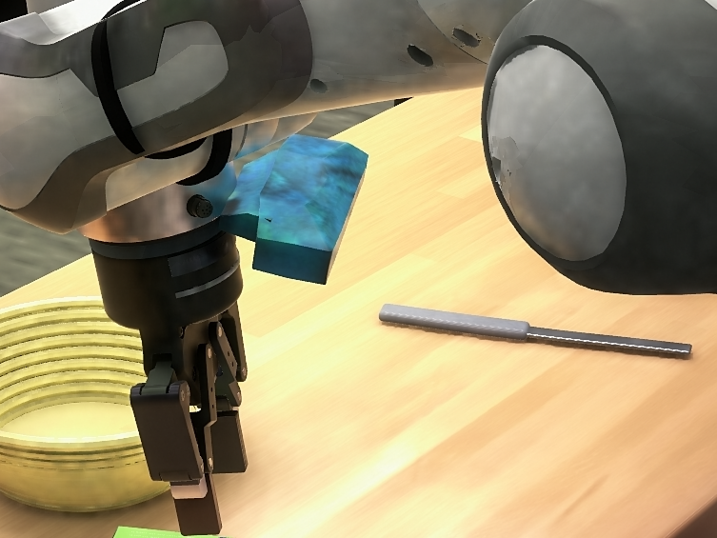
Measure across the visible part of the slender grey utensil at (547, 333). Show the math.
Actual size ≈ 22.6 cm
Edge pixels: (379, 312), (690, 352)
Size in the image = √((690 − 379)² + (352 − 312)²) = 314 px
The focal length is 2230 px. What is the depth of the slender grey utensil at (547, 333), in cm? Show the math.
Depth = focal length × actual size ÷ size in the image = 2230 × 22.6 ÷ 314 = 160.5 cm
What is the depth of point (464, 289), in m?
1.701
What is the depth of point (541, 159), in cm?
66.6
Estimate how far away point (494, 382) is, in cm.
156.3
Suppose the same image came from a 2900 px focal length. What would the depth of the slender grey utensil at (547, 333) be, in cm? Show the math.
Depth = focal length × actual size ÷ size in the image = 2900 × 22.6 ÷ 314 = 208.7 cm
